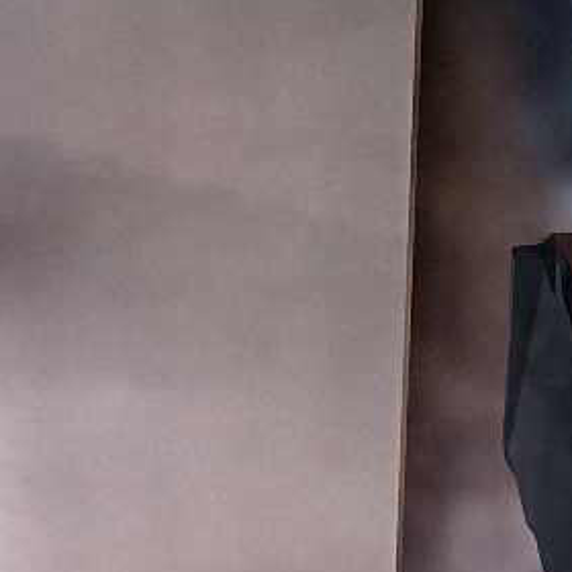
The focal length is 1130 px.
distance from camera to point x=182, y=211: 13.7 centimetres.
point x=160, y=123 range from camera: 13.2 centimetres.
point x=266, y=474 distance from lens: 15.2 centimetres.
point x=301, y=293 depth: 14.3 centimetres.
